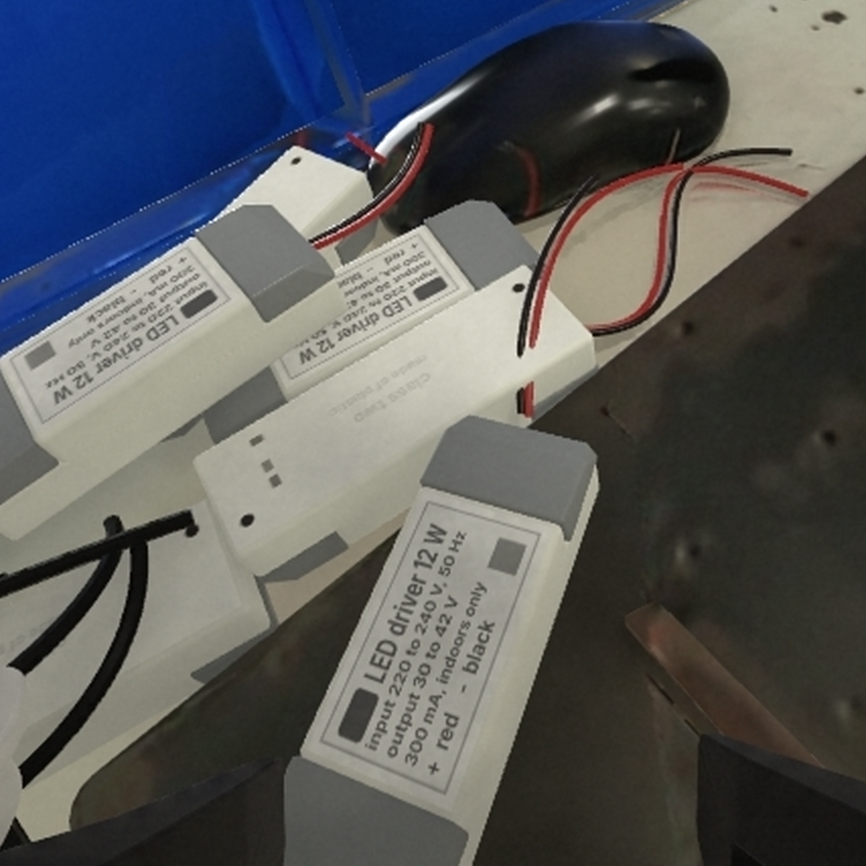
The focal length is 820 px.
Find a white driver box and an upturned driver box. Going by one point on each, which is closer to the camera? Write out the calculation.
White driver box: pixel (402, 678), depth ≈ 14.1 cm
Upturned driver box: pixel (329, 493), depth ≈ 17.4 cm
Depths: 14.1 < 17.4
Closer to the camera: white driver box
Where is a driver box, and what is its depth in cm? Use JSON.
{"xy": [408, 266], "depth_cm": 20.8}
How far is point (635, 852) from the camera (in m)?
0.140
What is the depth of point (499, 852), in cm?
14.4
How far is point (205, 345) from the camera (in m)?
0.181
